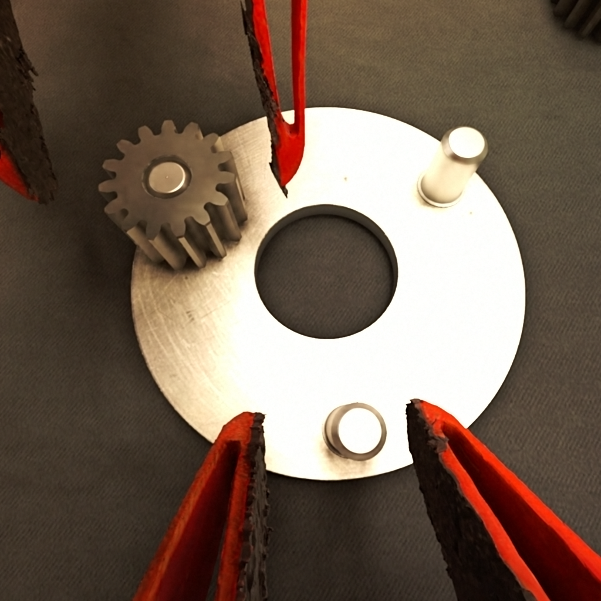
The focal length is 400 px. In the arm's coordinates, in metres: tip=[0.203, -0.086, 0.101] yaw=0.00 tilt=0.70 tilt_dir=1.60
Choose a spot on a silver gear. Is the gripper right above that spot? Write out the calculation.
Silver gear: at (164, 228)
Going straight down, the gripper lands at: (332, 427)
Error right in the image ≈ -0.045 m
Error up in the image ≈ 0.061 m
Image right, in the arm's axes = (cos(yaw), sin(yaw)) = (cos(0.00), sin(0.00)) = (1.000, 0.000)
Image up, in the arm's axes = (-sin(yaw), cos(yaw)) = (0.000, 1.000)
Move = error right · image right + error up · image up = -0.045 · (1.000, 0.000) + 0.061 · (0.000, 1.000) = (-0.045, 0.061) m
Target = tip + move = (0.203, -0.086) + (-0.045, 0.061) = (0.158, -0.025) m
Distance to move = √((-0.045)² + 0.061²) = 0.076 m
Lined up (within 0.02 m)? 0.076 ≥ 0.02, so no
